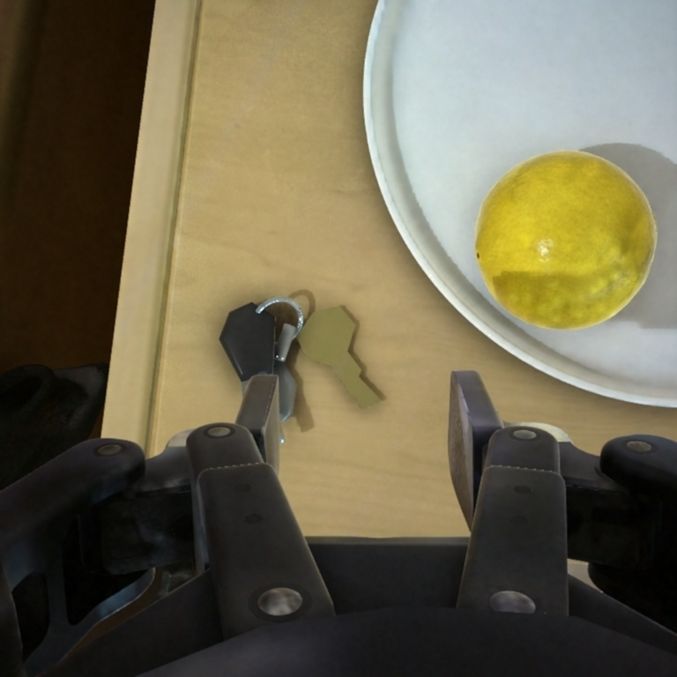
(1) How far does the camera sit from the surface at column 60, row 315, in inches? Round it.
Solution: The scene depth at the surface at column 60, row 315 is 19 in.
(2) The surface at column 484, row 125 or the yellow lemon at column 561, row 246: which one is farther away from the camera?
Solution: From the camera's viewpoint, the farther of the surface at column 484, row 125 and the yellow lemon at column 561, row 246 is the surface at column 484, row 125.
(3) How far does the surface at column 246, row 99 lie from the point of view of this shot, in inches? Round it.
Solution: The depth of the surface at column 246, row 99 is 13 in.
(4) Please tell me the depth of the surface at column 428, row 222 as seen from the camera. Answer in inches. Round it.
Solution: The surface at column 428, row 222 is at a depth of 13 in.
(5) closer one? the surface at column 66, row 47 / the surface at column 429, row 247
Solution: Of the two, the surface at column 66, row 47 and the surface at column 429, row 247, the one nearest the camera is the surface at column 429, row 247.
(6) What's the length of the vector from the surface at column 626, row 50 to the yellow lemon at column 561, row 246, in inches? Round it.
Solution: A string stretched from the surface at column 626, row 50 to the yellow lemon at column 561, row 246 would measure 5 in.
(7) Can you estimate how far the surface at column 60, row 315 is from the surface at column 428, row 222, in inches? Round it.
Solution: The real-world distance between the surface at column 428, row 222 and the surface at column 60, row 315 is approximately 10 in.
